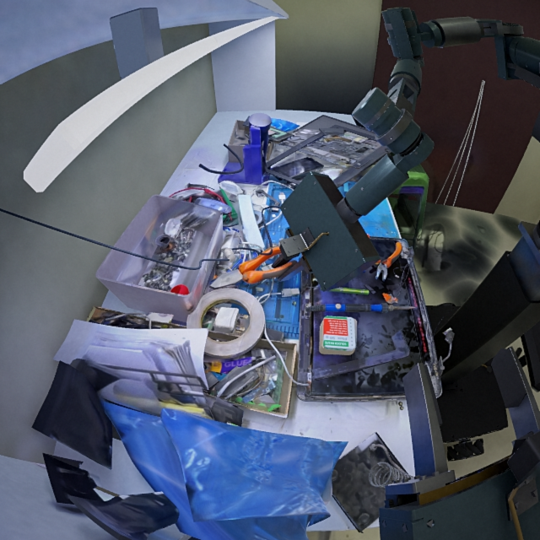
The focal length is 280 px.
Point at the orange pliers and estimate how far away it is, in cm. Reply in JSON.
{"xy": [238, 275], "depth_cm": 46.7}
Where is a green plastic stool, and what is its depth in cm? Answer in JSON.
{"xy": [417, 184], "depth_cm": 126.1}
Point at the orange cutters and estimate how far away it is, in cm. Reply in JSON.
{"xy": [380, 267], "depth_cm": 49.7}
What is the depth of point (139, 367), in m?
0.336
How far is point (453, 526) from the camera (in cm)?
7.1
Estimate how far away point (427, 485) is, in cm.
9.2
